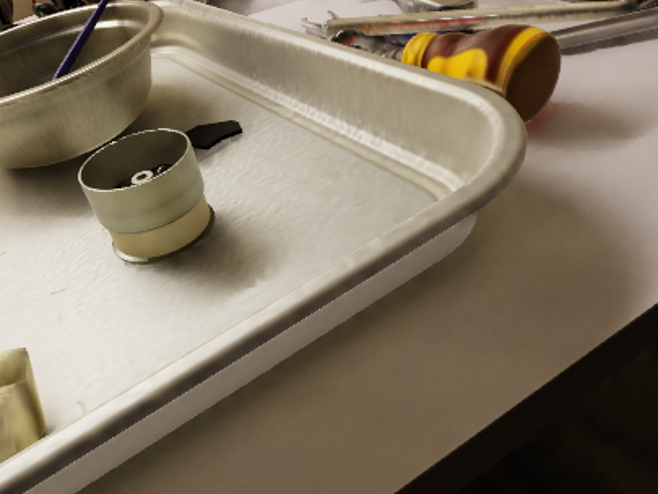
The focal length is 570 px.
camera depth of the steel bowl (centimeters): 25.7
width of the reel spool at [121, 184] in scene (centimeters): 3.8
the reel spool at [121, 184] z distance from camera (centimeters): 21.3
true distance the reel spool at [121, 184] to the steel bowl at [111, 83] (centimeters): 7.1
